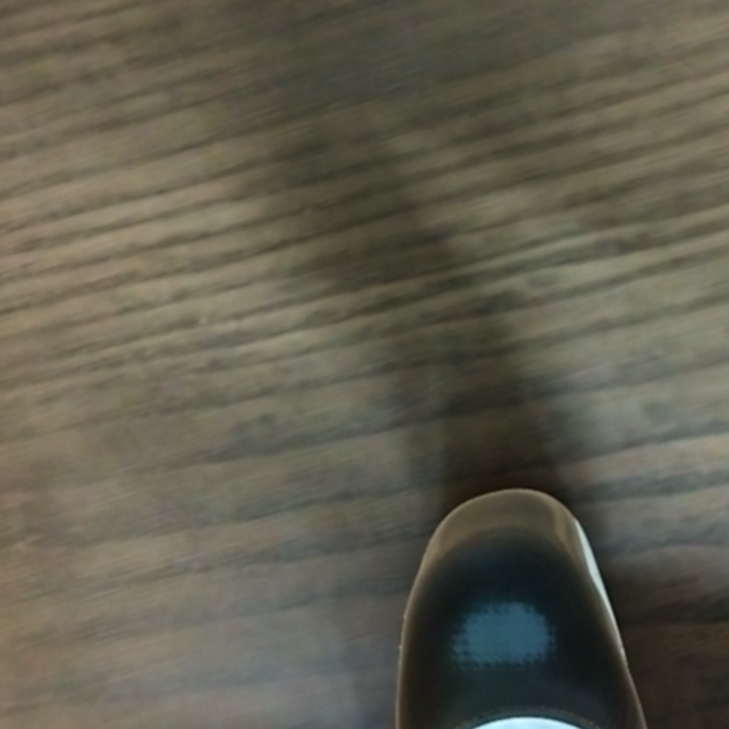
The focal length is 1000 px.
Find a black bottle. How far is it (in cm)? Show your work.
Position in the image: (487, 568)
Endpoints: (400, 639), (623, 651)
Size in the image = sqrt((623 - 400)^2 + (651 - 639)^2) = 223 px
Actual size: about 3.0 cm
Distance from the camera = focal length * actual size / size in the image = 1000 * 3.0 / 223 = 13.5 cm
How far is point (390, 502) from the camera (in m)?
0.203
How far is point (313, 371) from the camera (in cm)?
20.4
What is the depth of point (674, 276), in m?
0.203
